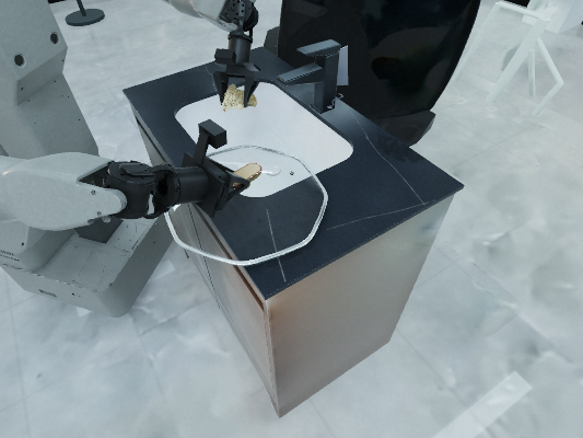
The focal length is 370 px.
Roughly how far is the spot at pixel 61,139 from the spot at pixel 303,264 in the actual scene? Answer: 848 mm.
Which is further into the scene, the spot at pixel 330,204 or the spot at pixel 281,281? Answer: The spot at pixel 330,204.
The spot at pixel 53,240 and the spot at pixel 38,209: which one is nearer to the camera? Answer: The spot at pixel 38,209.
